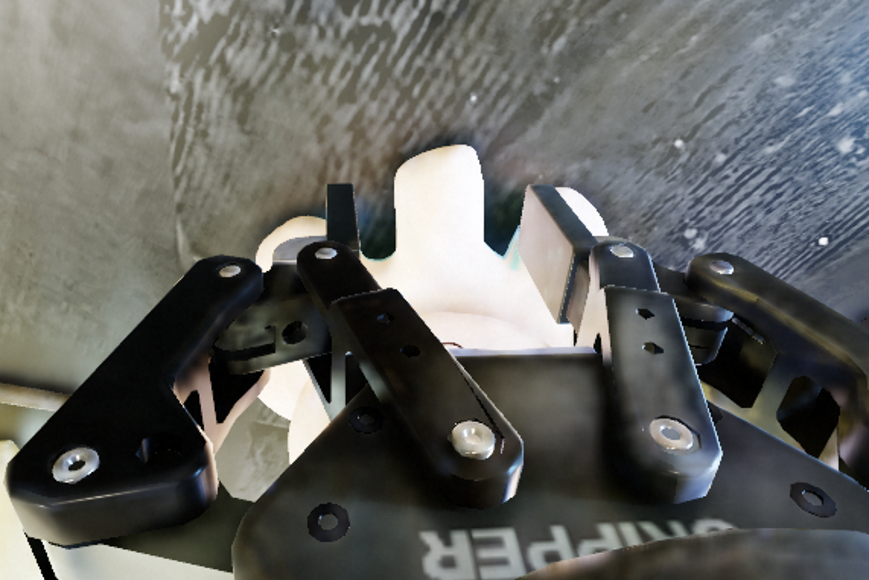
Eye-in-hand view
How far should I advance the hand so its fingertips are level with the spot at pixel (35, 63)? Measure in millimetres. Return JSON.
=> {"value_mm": 45}
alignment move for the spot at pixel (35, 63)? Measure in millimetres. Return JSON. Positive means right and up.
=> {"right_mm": -118, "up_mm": 33}
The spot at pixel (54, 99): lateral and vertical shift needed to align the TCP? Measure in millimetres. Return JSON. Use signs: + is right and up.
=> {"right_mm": -117, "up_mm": 21}
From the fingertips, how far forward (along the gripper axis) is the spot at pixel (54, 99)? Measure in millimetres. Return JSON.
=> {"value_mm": 47}
